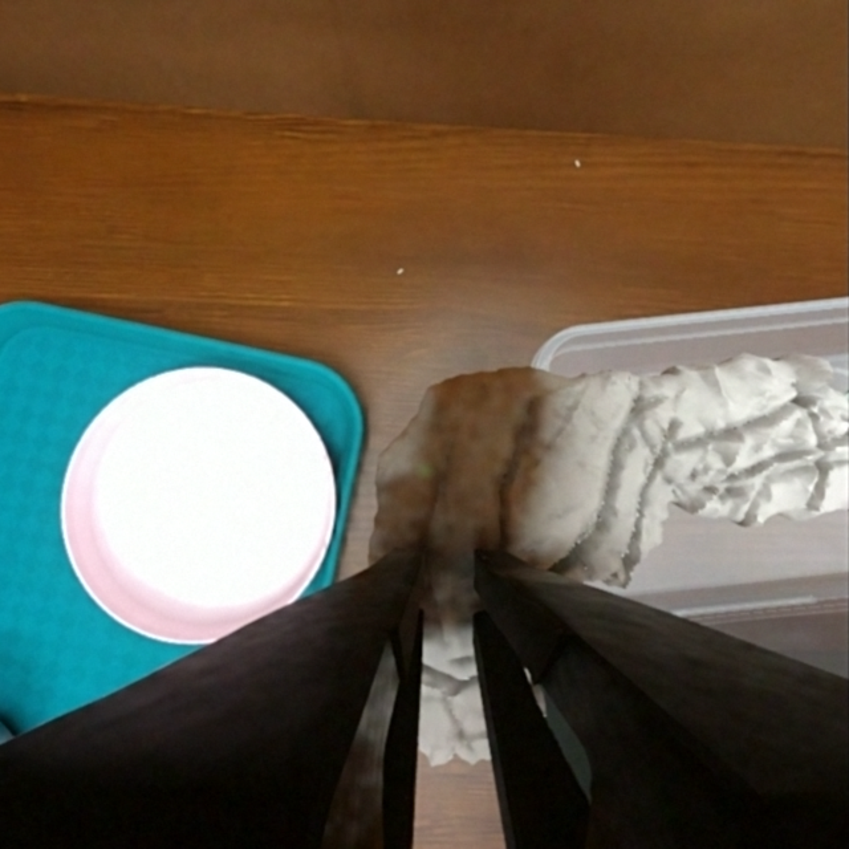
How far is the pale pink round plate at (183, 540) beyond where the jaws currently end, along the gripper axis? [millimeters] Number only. 132
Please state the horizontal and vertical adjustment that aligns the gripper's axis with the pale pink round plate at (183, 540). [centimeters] left: 18.3, then down: 7.2
